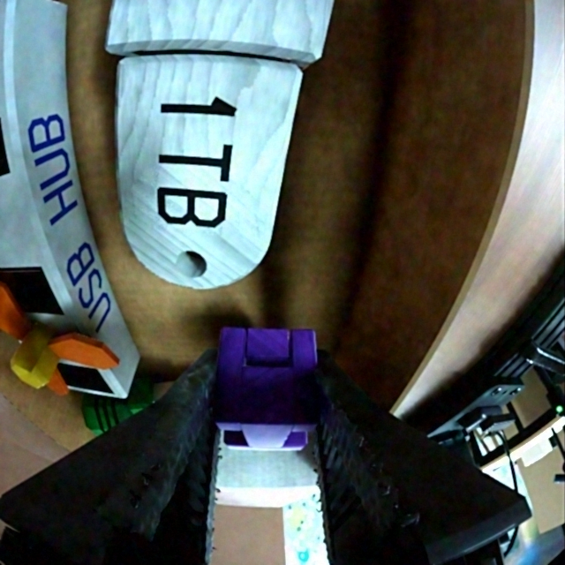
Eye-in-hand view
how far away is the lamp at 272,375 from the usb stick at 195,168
About 0.060 metres

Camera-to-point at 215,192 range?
About 0.068 metres

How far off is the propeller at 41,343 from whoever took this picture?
About 0.080 metres

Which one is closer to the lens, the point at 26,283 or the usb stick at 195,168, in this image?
The usb stick at 195,168

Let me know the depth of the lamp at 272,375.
About 0.077 metres

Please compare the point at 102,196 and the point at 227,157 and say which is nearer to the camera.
The point at 227,157

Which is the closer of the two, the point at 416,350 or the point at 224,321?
The point at 416,350

